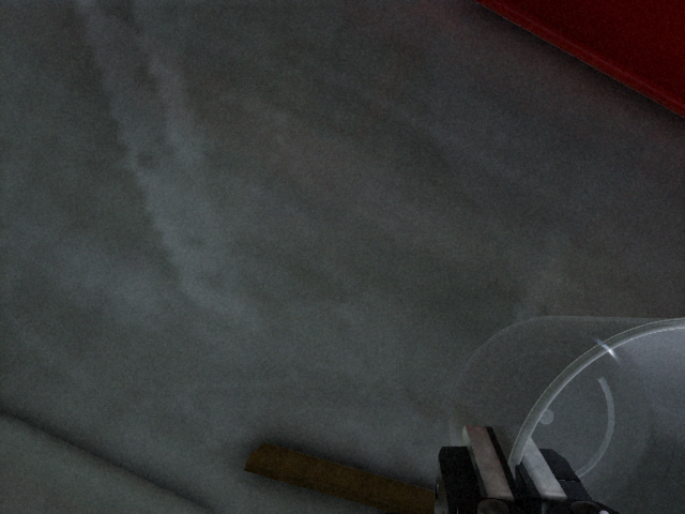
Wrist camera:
> What is the Euclidean distance between the surface at (108, 150) and the brown utensil at pixel (318, 469) in cm? Format: JSON
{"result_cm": 14.5}
> What's the camera depth reading for the surface at (188, 228) in cm? Format: JSON
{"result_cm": 26.1}
> Find the distance between the surface at (684, 311) and the surface at (105, 97). Answer in cm. Format: JSON
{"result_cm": 24.4}
